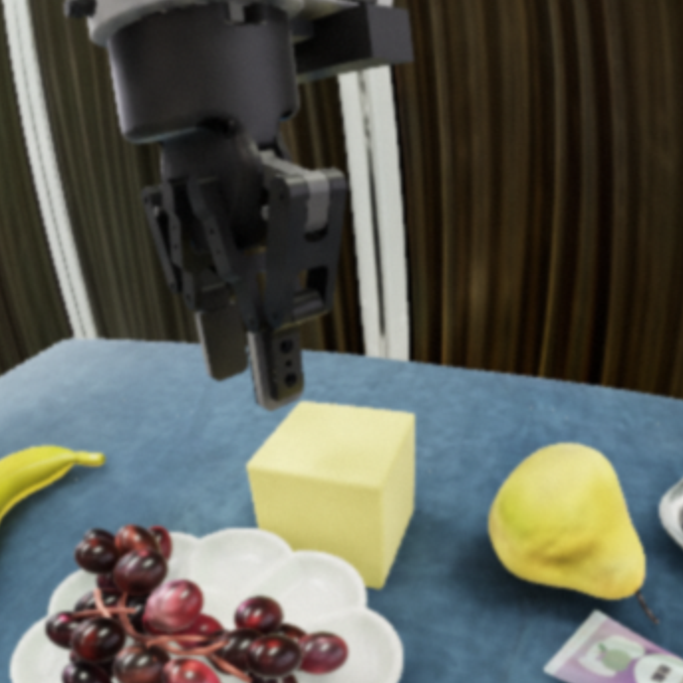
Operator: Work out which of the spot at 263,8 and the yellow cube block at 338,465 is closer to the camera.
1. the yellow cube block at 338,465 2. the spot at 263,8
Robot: 2
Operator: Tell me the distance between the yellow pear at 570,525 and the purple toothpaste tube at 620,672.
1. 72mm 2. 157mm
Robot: 1
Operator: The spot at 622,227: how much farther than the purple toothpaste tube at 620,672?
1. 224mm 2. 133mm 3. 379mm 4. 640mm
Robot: 3
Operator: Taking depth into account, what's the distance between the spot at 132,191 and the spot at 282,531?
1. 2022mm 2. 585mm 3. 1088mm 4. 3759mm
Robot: 2
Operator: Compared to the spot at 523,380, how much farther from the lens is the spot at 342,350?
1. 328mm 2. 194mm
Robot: 2
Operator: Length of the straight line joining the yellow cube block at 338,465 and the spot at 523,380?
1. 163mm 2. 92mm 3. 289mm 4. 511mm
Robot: 3
